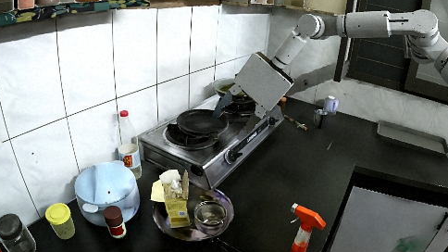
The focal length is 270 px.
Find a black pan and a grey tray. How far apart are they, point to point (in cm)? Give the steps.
Black pan: at (213, 128), depth: about 99.6 cm
Grey tray: at (404, 135), depth: about 148.0 cm
Offset in the image plane: about 106.7 cm
Depth offset = 148.0 - 99.6 = 48.4 cm
Straight-line distance = sqrt(offset in the image plane^2 + depth offset^2) = sqrt(106.7^2 + 48.4^2) = 117.2 cm
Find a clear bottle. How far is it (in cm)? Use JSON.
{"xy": [130, 140], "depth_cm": 84.9}
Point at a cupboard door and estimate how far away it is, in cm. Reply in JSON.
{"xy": [389, 241], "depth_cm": 123.6}
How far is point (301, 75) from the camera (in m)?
1.809
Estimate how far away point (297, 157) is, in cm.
119.7
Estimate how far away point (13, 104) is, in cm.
52.1
